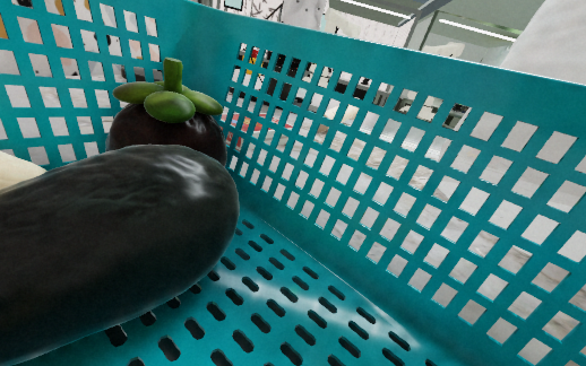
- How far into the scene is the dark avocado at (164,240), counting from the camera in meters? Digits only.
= 0.06
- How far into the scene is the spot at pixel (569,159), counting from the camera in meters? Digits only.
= 0.08
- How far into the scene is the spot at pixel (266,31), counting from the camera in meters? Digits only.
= 0.14
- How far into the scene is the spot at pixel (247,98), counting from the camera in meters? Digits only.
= 0.15
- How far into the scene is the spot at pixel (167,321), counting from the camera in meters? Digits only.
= 0.08
